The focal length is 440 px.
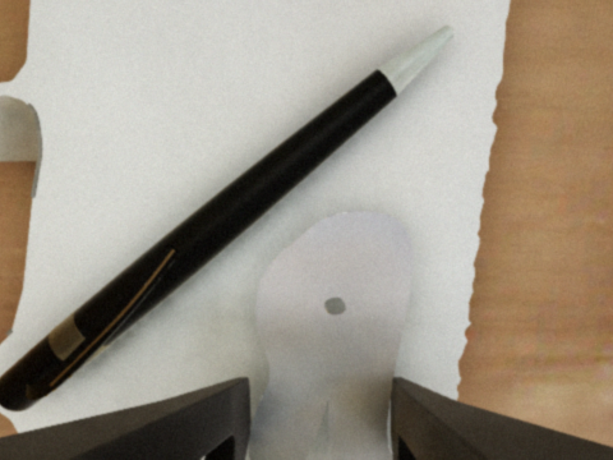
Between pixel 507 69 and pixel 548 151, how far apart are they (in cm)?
2.9

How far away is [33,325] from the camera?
0.13 meters

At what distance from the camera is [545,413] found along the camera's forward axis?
0.481 ft

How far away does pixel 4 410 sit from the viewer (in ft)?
0.43

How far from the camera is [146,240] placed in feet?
0.40

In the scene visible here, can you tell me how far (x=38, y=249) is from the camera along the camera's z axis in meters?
0.12

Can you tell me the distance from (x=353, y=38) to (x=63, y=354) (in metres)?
0.11

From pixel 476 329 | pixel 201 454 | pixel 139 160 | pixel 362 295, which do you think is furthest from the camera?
pixel 476 329

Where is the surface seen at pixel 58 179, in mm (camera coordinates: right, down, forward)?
(-64, -13, 120)

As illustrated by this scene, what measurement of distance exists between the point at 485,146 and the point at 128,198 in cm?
9.4

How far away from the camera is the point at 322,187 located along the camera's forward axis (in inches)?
4.49

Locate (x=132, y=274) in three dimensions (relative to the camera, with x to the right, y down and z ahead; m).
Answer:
(-0.042, 0.011, 0.110)

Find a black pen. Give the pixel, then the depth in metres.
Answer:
(127, 312), 0.108 metres

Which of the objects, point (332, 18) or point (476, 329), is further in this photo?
point (476, 329)

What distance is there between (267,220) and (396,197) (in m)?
0.04

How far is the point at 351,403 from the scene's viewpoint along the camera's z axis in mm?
102

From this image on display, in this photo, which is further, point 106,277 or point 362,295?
point 106,277

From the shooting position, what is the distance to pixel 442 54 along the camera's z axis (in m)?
0.11
